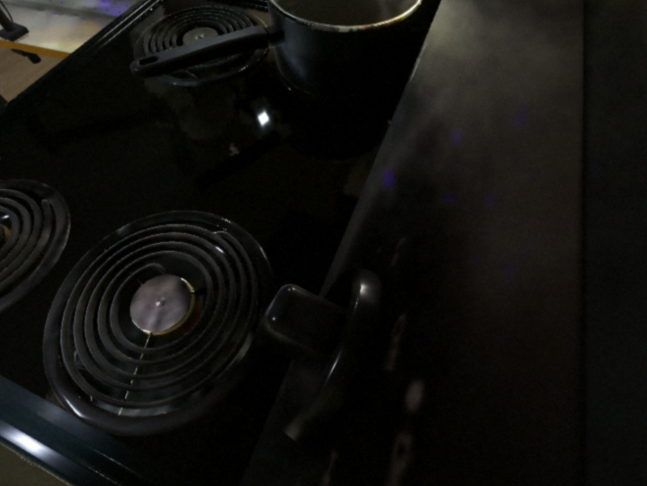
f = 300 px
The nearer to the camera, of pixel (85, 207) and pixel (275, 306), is pixel (275, 306).
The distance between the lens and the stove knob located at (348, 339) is 61 mm.
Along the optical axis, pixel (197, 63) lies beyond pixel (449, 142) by 280 mm.
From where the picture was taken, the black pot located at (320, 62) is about 400 mm away.
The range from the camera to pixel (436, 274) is 52 mm.
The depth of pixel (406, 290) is 60 mm.
